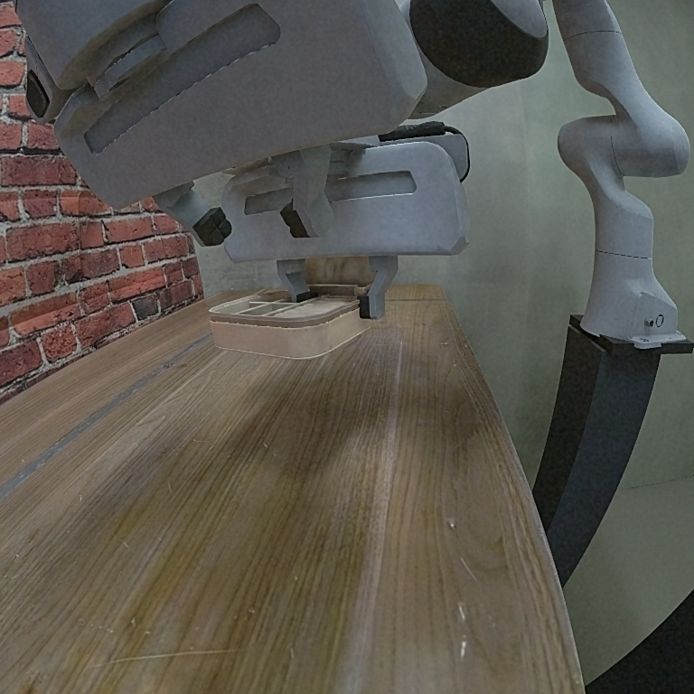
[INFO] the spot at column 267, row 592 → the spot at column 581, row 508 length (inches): 27.6
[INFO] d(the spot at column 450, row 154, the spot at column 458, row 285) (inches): 34.2
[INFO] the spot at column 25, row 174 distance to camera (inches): 15.5
